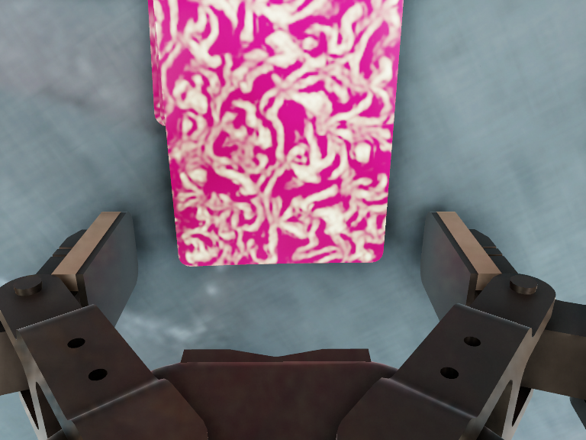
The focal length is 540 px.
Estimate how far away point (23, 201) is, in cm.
14.8
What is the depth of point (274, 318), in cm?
16.5
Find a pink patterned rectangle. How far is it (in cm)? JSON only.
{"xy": [157, 105], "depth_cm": 13.5}
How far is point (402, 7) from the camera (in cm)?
12.3
